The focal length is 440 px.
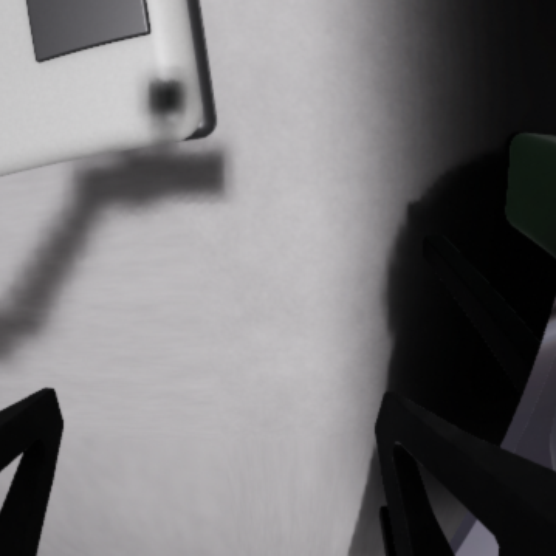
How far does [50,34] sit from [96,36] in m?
0.062

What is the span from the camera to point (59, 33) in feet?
1.362

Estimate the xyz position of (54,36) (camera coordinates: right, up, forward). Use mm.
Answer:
(-252, 295, 416)

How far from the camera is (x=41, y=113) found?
46.2cm

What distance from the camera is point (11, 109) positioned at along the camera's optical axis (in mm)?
455

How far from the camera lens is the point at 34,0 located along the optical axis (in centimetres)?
39.3

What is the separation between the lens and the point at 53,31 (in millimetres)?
413

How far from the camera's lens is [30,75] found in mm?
439

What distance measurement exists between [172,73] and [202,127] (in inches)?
4.46

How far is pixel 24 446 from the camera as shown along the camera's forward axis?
8.2 centimetres

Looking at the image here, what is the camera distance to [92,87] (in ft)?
1.489

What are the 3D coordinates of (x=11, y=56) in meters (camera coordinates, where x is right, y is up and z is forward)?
(-0.320, 0.287, 0.426)

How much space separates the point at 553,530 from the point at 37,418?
107 mm

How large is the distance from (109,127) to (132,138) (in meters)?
0.032

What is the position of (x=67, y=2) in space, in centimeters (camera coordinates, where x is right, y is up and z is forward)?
(-23.2, 33.1, 40.0)

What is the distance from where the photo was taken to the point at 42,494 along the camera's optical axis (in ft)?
0.291
